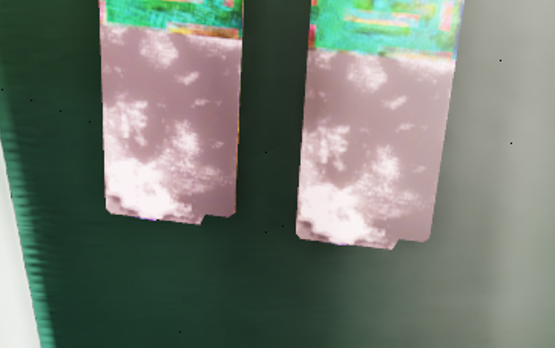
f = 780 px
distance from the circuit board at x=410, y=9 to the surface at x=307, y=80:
33 millimetres.
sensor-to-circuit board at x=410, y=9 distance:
202 millimetres.
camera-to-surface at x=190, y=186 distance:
230 millimetres.
